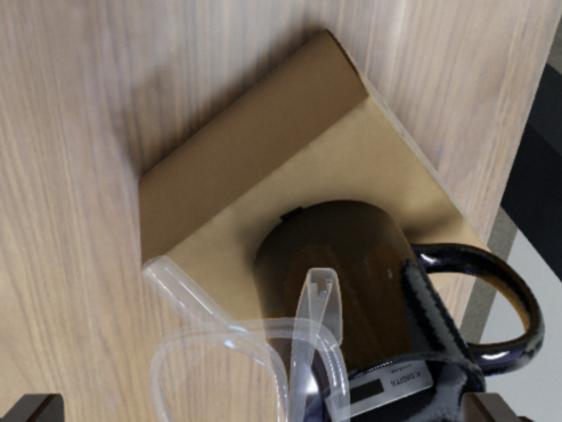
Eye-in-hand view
Query: What distance separates the clear glasses at pixel (281, 420) from the camera? Round it.
Result: 15 cm
Query: Estimate how far from the lens pixel (141, 379) is. Round it.
Result: 53 cm
Query: Could you figure out which of pixel (110, 181) and pixel (328, 241) is farther away?
Result: Pixel (110, 181)
